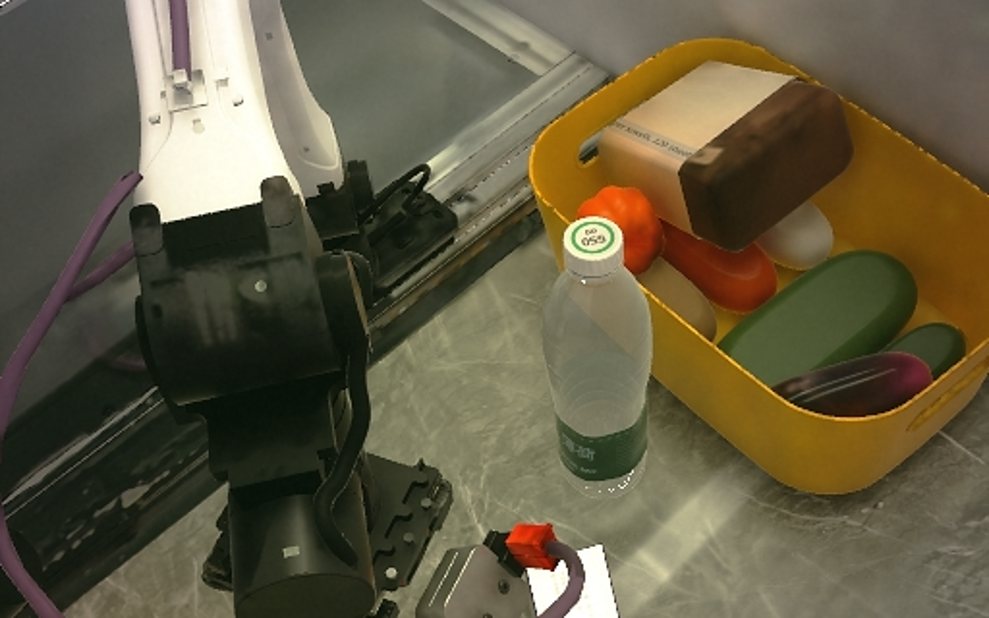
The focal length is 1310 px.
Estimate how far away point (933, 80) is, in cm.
81.9
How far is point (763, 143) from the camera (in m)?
0.845
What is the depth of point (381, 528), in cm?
63.5
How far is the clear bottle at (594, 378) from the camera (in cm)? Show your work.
True span ≈ 5.8 cm
Opposite edges: (548, 378), (648, 378)
Apparent span = 648 - 548 = 100 px
Distance from the camera = focal length × true span / apparent span = 1310 × 5.8 / 100 = 76.0 cm
